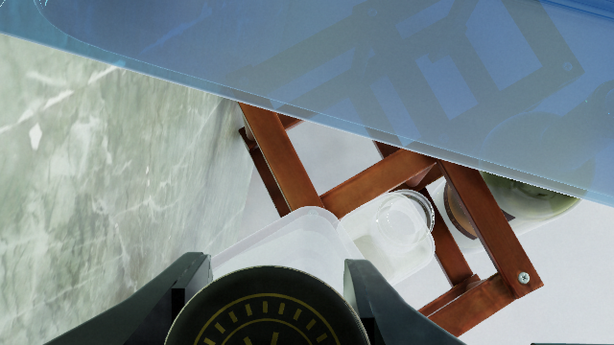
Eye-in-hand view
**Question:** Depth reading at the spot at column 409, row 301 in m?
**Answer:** around 0.742 m

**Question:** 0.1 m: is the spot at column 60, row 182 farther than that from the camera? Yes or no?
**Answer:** yes

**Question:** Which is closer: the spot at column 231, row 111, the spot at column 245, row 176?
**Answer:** the spot at column 231, row 111

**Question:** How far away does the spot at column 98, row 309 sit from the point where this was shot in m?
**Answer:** around 0.302 m

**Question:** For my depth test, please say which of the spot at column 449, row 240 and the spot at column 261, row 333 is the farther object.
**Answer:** the spot at column 449, row 240

